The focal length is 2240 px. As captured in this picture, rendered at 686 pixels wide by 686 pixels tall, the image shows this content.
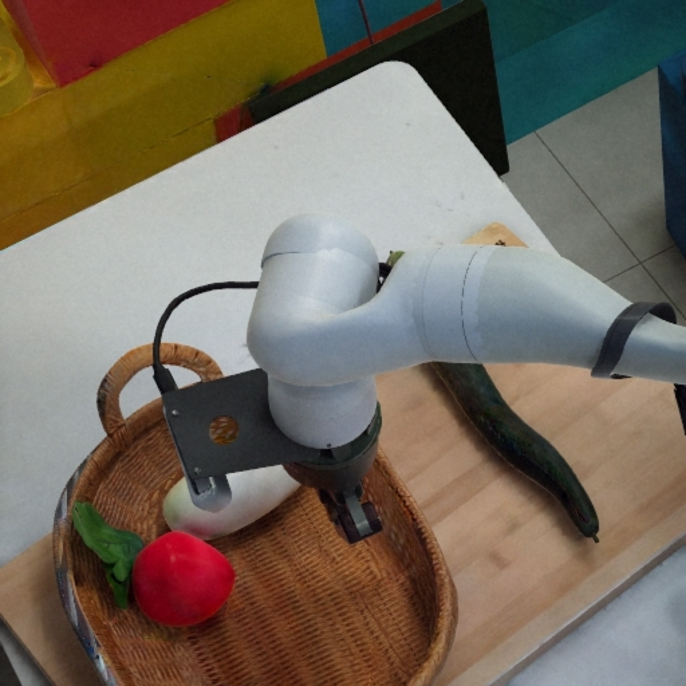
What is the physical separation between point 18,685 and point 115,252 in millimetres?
616

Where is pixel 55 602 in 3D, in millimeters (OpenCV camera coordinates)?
(-241, 217, 1882)

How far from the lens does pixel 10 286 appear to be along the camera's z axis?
2.12 metres

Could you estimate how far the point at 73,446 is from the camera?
2.00 metres

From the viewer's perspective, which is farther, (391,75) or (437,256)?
(391,75)

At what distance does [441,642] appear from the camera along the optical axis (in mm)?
1726

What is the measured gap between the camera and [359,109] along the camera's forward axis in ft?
7.15

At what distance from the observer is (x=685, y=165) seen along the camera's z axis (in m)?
2.54

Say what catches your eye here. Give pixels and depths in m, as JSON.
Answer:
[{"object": "red radish", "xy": [174, 578], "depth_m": 1.789}, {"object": "green cucumber", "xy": [555, 472], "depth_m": 1.839}]

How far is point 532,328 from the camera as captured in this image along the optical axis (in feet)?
4.22

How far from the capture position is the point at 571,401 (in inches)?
75.65

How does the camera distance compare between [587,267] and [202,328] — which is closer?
[202,328]

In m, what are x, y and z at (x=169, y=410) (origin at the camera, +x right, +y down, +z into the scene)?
(-0.120, 0.047, 1.547)

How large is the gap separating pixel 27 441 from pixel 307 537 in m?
0.29

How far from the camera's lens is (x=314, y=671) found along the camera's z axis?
1797 mm

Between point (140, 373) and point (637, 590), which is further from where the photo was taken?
point (140, 373)

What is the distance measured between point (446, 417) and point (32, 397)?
385mm

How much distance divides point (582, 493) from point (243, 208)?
48.8cm
